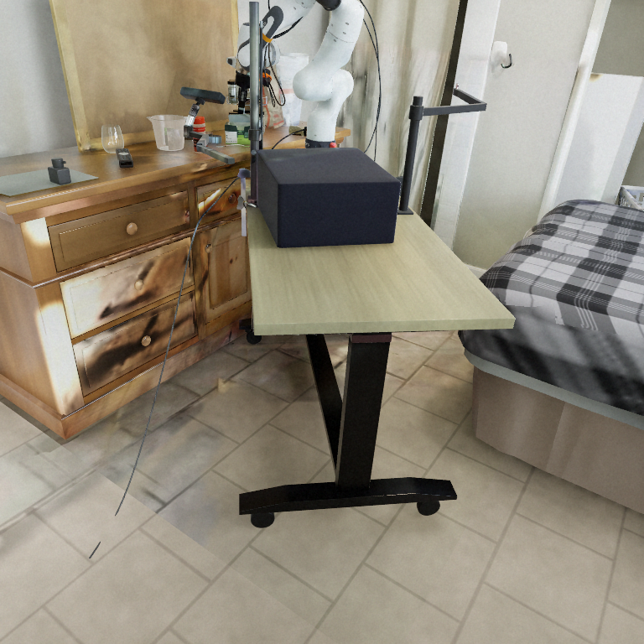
**Which of the plastic measuring pitcher at pixel (169, 124) and the dark box at pixel (327, 201) is the camera farther from?**
the plastic measuring pitcher

**Tell me the distance between the dark box at pixel (327, 201) and the wooden furniture at pixel (134, 351).**
1.04 m

**What's the camera depth reading for the wooden furniture at pixel (134, 351)?**
2.06 m

**Tell me how far into the scene the point at (200, 410) sits, measured from the camera.**
2.10 m

**quick q: the point at (19, 92) under 3 m from the cam? (Y/N)**
Y

